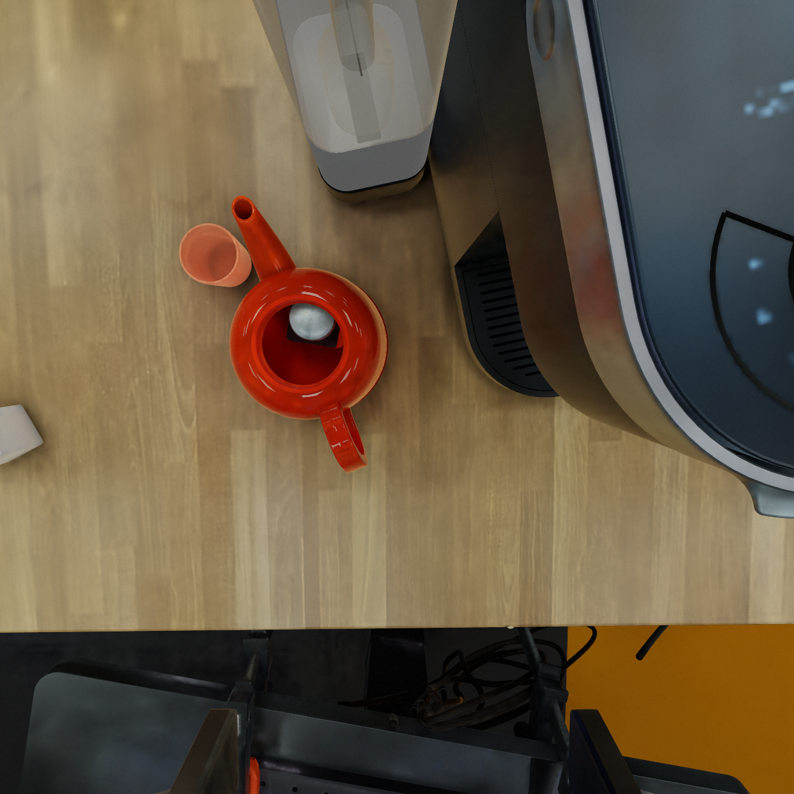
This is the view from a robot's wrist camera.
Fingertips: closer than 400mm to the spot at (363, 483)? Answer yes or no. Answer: Yes.
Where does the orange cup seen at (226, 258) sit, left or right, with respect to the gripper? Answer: Left.
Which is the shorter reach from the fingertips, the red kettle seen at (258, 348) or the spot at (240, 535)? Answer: The red kettle seen at (258, 348).
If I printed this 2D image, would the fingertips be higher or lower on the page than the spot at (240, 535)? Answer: Lower.
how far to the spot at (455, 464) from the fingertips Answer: 298mm.
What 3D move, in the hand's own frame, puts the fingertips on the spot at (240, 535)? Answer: Left by 126mm, down by 51mm, forward by 292mm.
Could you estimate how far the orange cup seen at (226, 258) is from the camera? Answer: 435mm.
